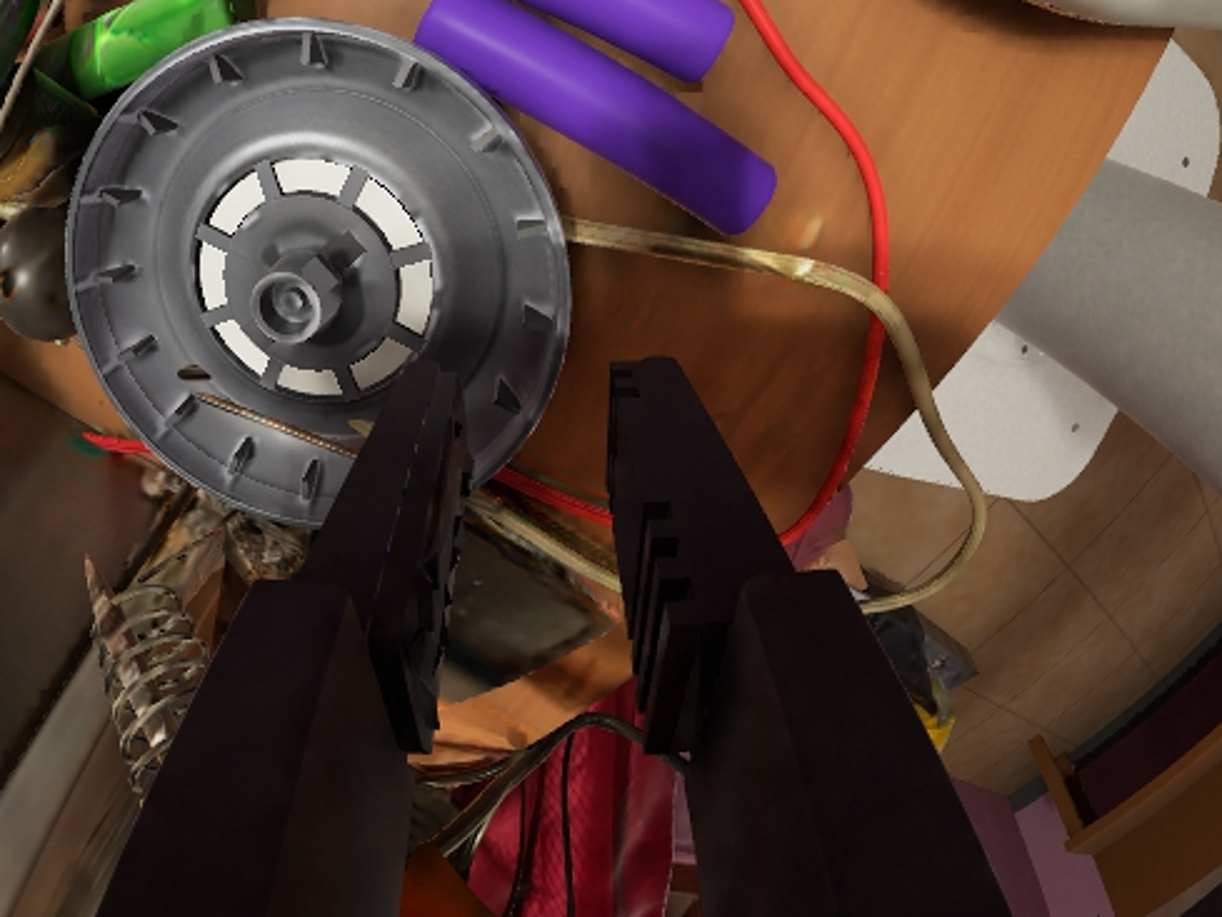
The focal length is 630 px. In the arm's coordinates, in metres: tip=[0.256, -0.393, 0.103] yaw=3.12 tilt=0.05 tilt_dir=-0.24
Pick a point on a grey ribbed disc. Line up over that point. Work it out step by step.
Grey ribbed disc: pixel (206, 186)
Spot straight below the gripper: (551, 287)
Gap right in the image ≈ -0.067 m
Gap up in the image ≈ 0.024 m
Image right, in the arm's axes = (cos(yaw), sin(yaw)) = (cos(3.12), sin(3.12)) = (-1.000, 0.022)
Image up, in the arm's axes = (-sin(yaw), cos(yaw)) = (-0.022, -1.000)
Move = gap right * image right + gap up * image up = -0.067 * (-1.000, 0.022) + 0.024 * (-0.022, -1.000) = (0.066, -0.025) m
Target = tip + move = (0.256, -0.393) + (0.066, -0.025) = (0.322, -0.418) m
Distance to move = sqrt(0.066^2 + (-0.025)^2) = 0.071 m
Lined up before the move (within 0.02 m)? 0.071 >= 0.02, so no
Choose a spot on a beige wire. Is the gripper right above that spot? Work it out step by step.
Beige wire: pixel (878, 303)
Spot straight below the gripper: (551, 287)
Gap right in the image ≈ 0.068 m
Gap up in the image ≈ -0.003 m
Image right, in the arm's axes = (cos(yaw), sin(yaw)) = (cos(3.12), sin(3.12)) = (-1.000, 0.022)
Image up, in the arm's axes = (-sin(yaw), cos(yaw)) = (-0.022, -1.000)
Move = gap right * image right + gap up * image up = 0.068 * (-1.000, 0.022) + (-0.003) * (-0.022, -1.000) = (-0.068, 0.004) m
Target = tip + move = (0.256, -0.393) + (-0.068, 0.004) = (0.188, -0.389) m
Distance to move = sqrt((-0.068)^2 + 0.004^2) = 0.068 m
Lined up (within 0.02 m)? 0.068 >= 0.02, so no
